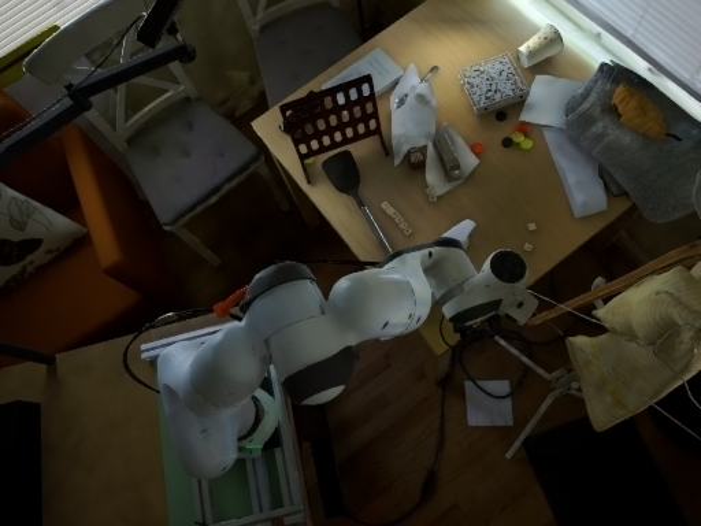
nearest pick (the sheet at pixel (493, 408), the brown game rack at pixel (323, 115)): the brown game rack
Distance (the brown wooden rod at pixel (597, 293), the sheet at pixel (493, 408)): 1.22 metres
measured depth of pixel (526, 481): 1.86 metres
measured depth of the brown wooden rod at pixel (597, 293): 0.84 metres
